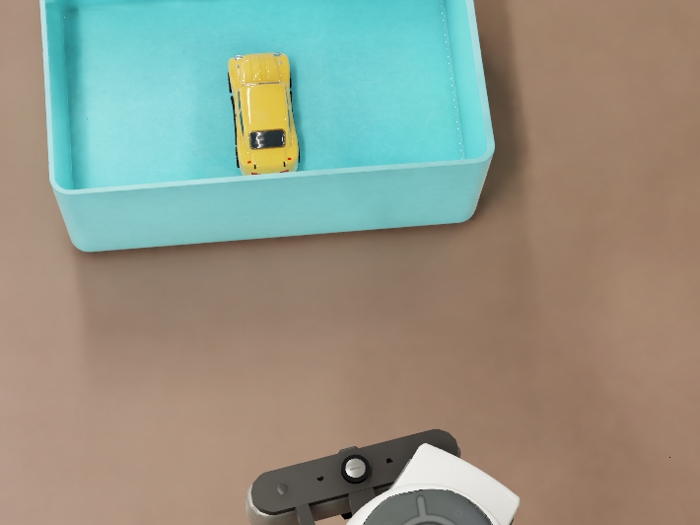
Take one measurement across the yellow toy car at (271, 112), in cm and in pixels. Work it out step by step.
Actual size ≈ 4.5 cm
Endpoints: (233, 116), (292, 110)
Apparent size = √((292 − 233)² + (116 − 110)²) = 59 px
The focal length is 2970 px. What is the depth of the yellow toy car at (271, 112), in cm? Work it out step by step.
Depth = focal length × actual size ÷ apparent size = 2970 × 4.5 ÷ 59 = 226.5 cm
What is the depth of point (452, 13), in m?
2.285
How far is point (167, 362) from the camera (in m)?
2.170
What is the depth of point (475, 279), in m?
2.210
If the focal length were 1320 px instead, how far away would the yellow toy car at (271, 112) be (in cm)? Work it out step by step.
Depth = focal length × actual size ÷ apparent size = 1320 × 4.5 ÷ 59 = 100.7 cm
